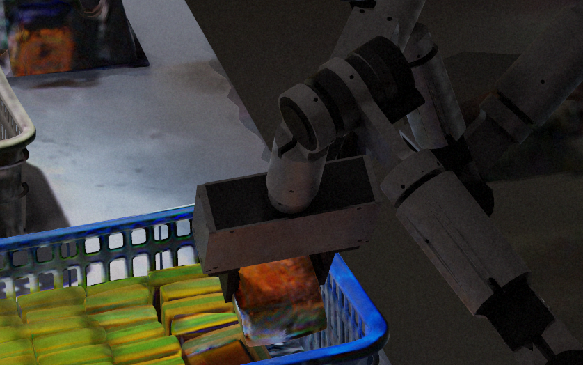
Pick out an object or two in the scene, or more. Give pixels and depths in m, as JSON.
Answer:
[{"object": "cake block", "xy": [56, 359], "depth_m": 2.333}, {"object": "tape dispenser", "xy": [99, 35], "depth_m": 3.456}]

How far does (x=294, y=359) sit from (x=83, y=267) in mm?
431

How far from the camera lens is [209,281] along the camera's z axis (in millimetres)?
2478

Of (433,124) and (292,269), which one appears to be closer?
(292,269)

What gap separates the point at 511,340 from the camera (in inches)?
65.92

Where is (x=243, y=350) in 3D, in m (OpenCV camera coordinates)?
(-0.049, 0.168, 2.341)

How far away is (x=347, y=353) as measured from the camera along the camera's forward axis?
2.165 meters

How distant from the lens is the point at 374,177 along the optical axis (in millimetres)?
1865

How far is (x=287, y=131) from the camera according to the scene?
175.8cm

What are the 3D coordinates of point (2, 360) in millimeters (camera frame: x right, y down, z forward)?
(-290, 178, 2344)

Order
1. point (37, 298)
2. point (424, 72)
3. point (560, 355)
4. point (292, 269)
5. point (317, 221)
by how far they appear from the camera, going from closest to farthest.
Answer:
point (560, 355) → point (317, 221) → point (292, 269) → point (424, 72) → point (37, 298)

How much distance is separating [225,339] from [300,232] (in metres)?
0.496

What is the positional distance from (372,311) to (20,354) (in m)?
0.375

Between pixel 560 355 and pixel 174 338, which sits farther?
pixel 174 338

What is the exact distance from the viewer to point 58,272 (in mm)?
2510

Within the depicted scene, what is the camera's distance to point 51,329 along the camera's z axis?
240.3cm

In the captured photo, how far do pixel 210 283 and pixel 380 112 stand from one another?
0.786 m

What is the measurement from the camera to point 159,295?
2.498m
